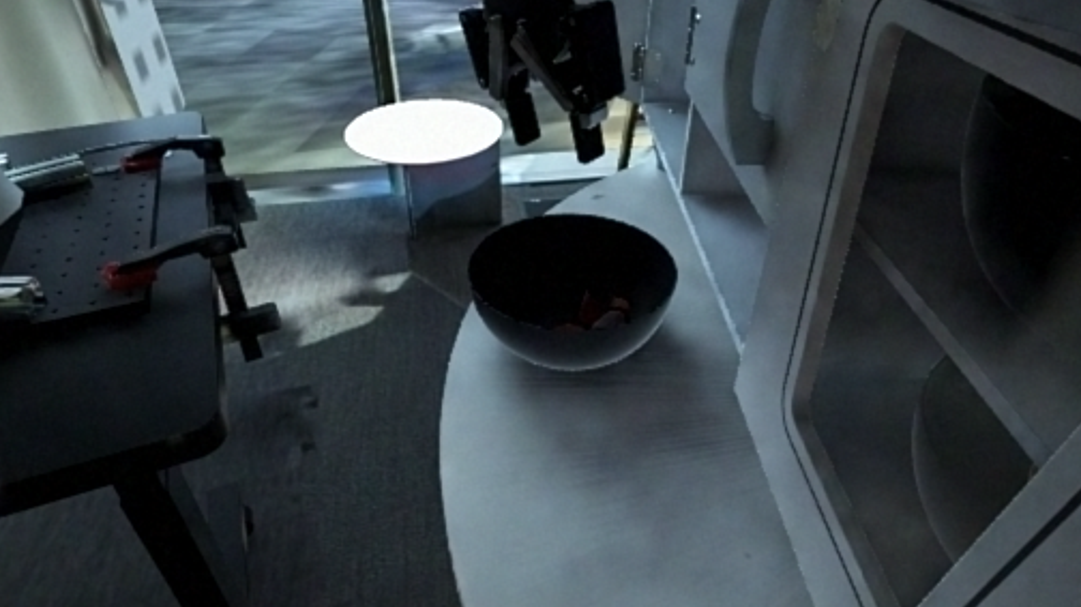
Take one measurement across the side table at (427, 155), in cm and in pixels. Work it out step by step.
True size ≈ 41.1 cm
Opposite edges: (417, 101), (442, 229)
Size in pixels = √((442 - 417)² + (229 - 101)²) = 130 px
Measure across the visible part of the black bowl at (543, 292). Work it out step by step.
True size ≈ 16.9 cm
Opposite edges: (467, 281), (671, 301)
Size in pixels = √((671 - 467)² + (301 - 281)²) = 205 px
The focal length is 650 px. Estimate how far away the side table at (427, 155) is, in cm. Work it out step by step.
Depth = focal length × true size / size in pixels = 650 × 41.1 / 130 = 205.5 cm
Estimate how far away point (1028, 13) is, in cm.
13.2
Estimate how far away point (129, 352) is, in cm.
47.3
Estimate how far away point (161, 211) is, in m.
0.64
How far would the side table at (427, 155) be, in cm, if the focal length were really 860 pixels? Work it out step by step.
Depth = focal length × true size / size in pixels = 860 × 41.1 / 130 = 271.9 cm
